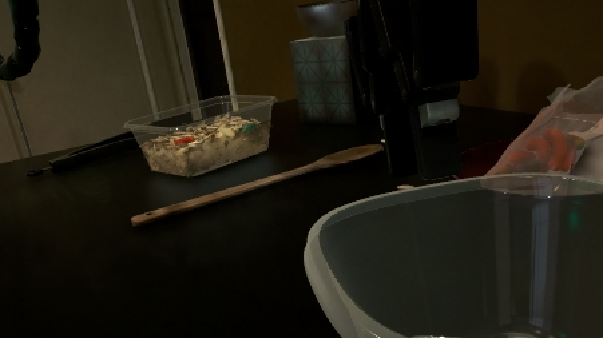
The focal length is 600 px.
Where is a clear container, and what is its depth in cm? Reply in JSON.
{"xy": [206, 142], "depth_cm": 73.8}
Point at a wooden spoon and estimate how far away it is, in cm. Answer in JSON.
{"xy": [150, 217], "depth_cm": 59.5}
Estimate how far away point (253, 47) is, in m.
1.64
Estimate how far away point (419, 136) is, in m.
0.30
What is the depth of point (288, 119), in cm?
101.7
